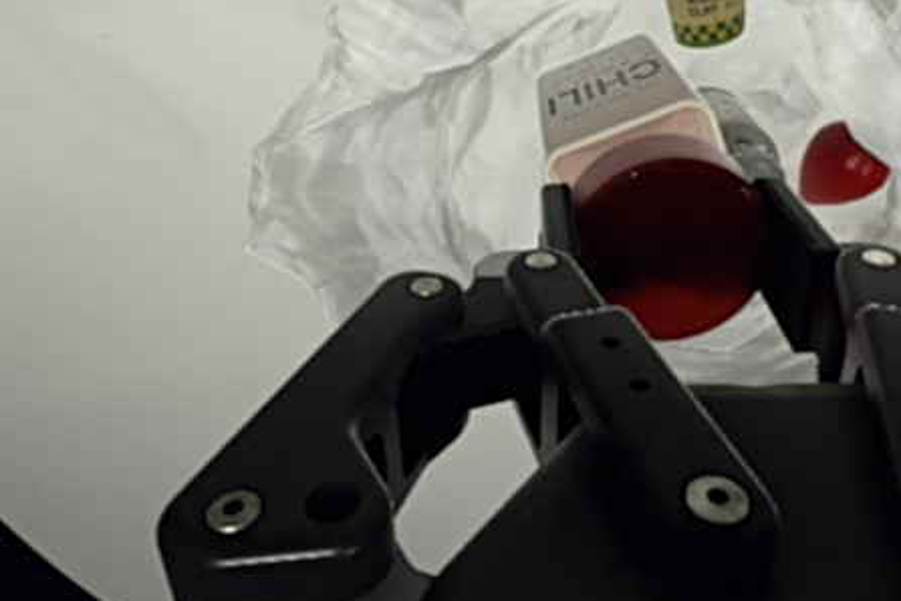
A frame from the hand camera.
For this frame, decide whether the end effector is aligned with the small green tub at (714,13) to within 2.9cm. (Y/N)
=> N
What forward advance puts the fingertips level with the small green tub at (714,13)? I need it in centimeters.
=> 19.5cm
